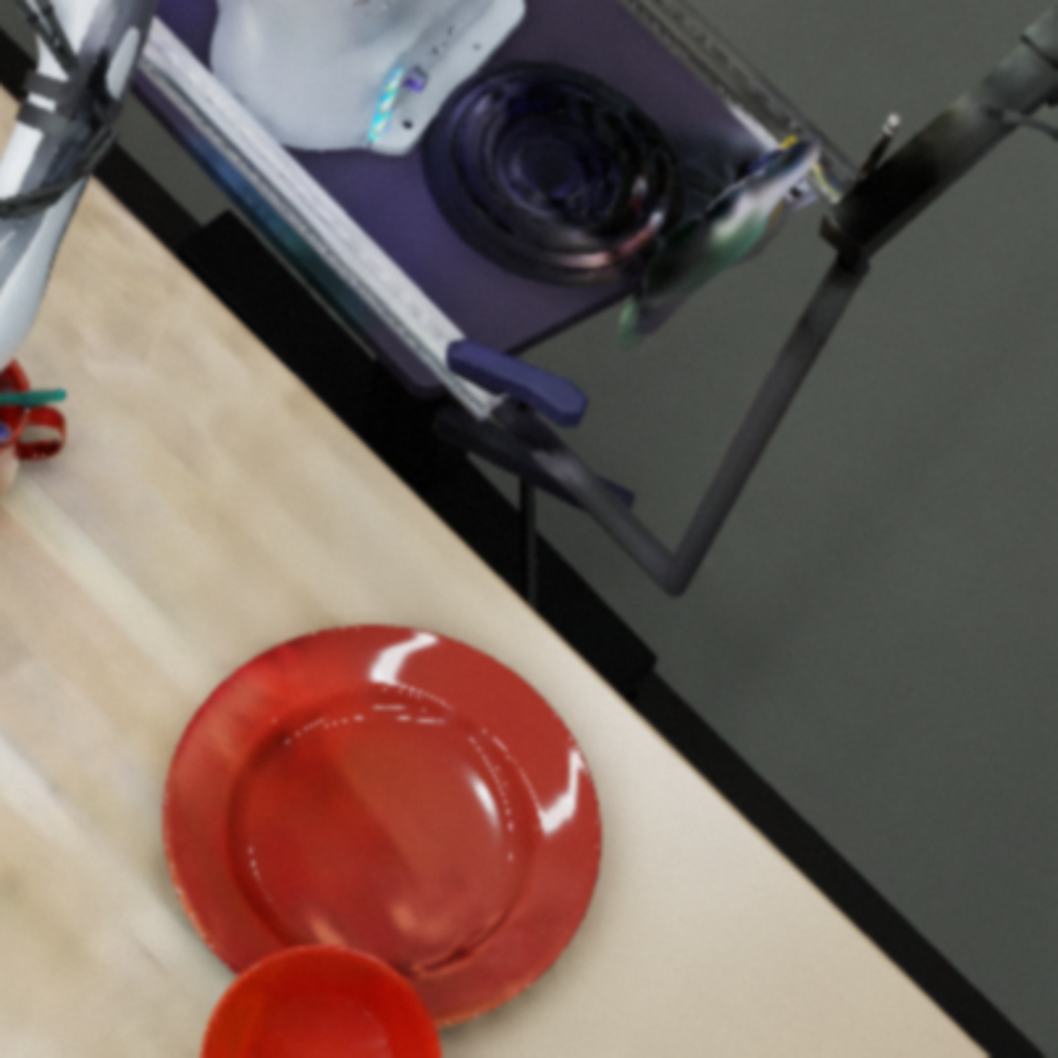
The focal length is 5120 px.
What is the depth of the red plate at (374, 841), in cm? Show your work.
Actual size ≈ 26.5 cm
Edge pixels: (171, 760), (598, 873)
Size in the image = √((598 - 171)² + (873 - 760)²) = 442 px
Depth = focal length · actual size / size in the image = 5120 · 26.5 / 442 = 307.0 cm
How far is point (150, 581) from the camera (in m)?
3.177
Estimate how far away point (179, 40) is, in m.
3.484
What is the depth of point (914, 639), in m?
4.279
